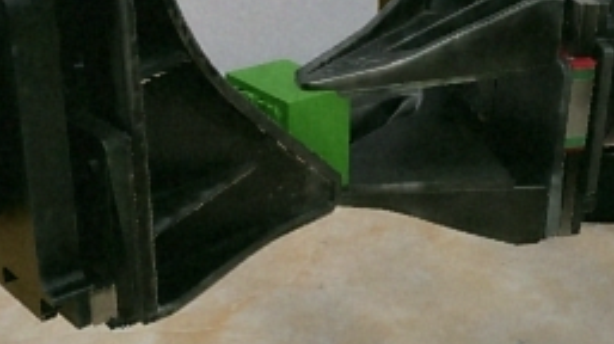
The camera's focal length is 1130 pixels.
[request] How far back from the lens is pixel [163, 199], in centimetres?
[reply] About 28.4 centimetres from the camera.
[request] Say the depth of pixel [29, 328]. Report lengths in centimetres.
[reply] Estimated at 53.6 centimetres.
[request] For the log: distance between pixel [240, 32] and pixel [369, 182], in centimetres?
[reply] It comes to 49.1 centimetres.
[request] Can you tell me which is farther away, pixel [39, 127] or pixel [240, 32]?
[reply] Pixel [240, 32] lies farther out.
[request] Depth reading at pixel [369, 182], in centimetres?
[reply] That's 34.0 centimetres.
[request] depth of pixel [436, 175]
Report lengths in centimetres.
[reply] It's roughly 34.9 centimetres from the lens.
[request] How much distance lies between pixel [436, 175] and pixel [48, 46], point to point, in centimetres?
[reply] Just about 14.7 centimetres.
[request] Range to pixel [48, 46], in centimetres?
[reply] It's roughly 23.9 centimetres from the lens.
